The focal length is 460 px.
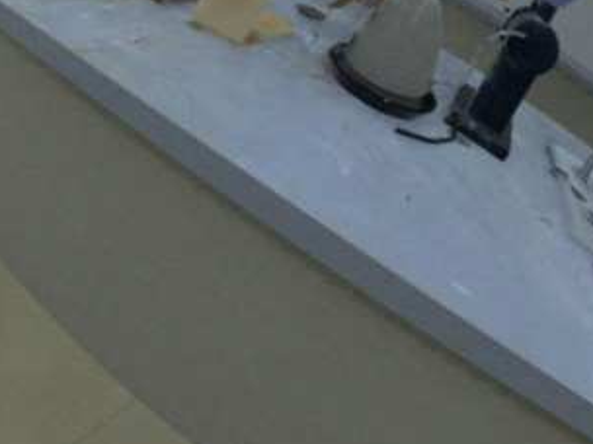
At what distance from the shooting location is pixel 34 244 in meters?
0.935

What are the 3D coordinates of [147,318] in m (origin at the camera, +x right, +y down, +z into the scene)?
(-0.275, 0.191, 0.825)

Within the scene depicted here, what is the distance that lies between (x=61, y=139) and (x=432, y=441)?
78.1 centimetres

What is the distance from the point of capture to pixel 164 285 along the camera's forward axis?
0.741 meters

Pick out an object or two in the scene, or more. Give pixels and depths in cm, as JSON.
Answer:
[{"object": "black coffee grinder", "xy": [488, 115], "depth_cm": 73.2}, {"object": "silver kettle", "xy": [404, 49], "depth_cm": 60.5}]

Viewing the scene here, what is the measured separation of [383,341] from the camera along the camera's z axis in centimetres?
58.2

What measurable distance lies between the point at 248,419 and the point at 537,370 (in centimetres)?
59.1

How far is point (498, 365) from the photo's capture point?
1.376 feet

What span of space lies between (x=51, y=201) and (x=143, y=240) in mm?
255

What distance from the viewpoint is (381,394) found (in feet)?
2.085

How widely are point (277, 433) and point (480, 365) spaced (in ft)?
1.682

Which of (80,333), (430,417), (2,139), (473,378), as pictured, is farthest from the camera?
(80,333)

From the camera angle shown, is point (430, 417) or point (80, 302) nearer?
point (430, 417)

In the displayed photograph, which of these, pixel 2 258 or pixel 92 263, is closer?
pixel 92 263

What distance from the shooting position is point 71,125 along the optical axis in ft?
2.164

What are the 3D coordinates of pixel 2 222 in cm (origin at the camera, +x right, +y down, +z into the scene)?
(-73.1, 3.1, 98.2)

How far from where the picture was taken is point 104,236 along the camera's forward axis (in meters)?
0.761

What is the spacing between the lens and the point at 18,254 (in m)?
1.015
